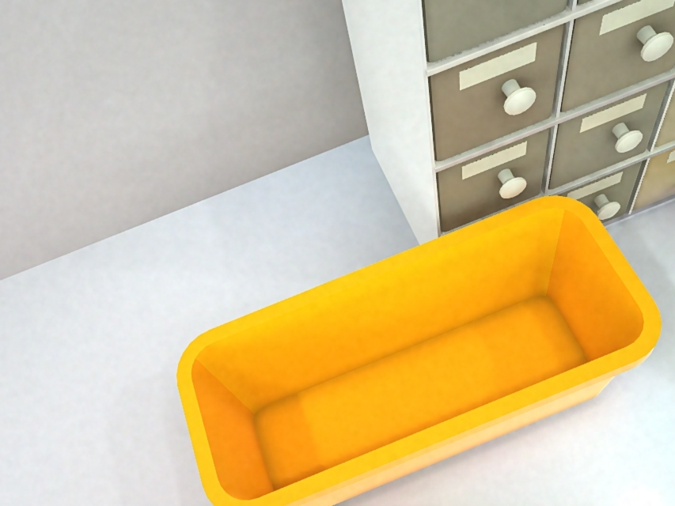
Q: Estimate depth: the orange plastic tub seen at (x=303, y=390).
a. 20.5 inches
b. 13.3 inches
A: a. 20.5 inches
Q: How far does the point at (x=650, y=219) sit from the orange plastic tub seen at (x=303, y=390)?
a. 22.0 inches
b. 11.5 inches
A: b. 11.5 inches
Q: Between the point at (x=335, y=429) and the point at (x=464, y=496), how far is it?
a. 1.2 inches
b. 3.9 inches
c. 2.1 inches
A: b. 3.9 inches
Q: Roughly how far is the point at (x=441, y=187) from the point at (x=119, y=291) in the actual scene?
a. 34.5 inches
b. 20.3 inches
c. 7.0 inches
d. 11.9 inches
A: d. 11.9 inches
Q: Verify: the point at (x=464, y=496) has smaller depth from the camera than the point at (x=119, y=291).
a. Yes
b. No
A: a. Yes
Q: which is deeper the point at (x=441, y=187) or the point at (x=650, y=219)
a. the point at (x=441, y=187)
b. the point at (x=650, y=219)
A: b. the point at (x=650, y=219)
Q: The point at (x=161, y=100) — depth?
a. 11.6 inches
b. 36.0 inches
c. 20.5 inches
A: c. 20.5 inches
